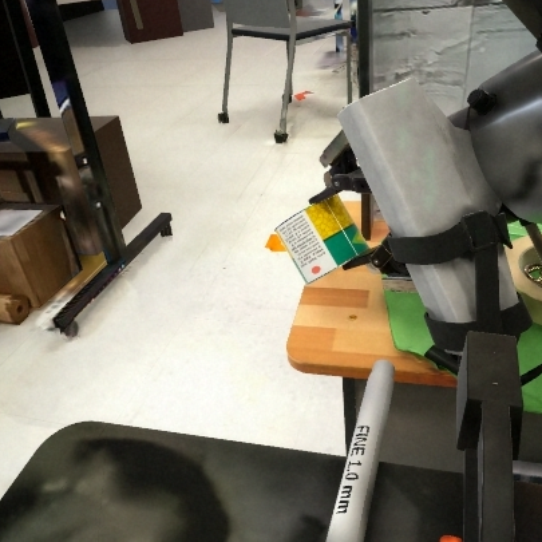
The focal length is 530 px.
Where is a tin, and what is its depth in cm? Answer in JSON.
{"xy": [313, 238], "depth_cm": 42.9}
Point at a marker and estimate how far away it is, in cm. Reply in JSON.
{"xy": [364, 444], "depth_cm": 19.6}
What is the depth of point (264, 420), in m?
1.119
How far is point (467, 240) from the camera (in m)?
0.246
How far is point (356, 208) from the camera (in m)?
0.665
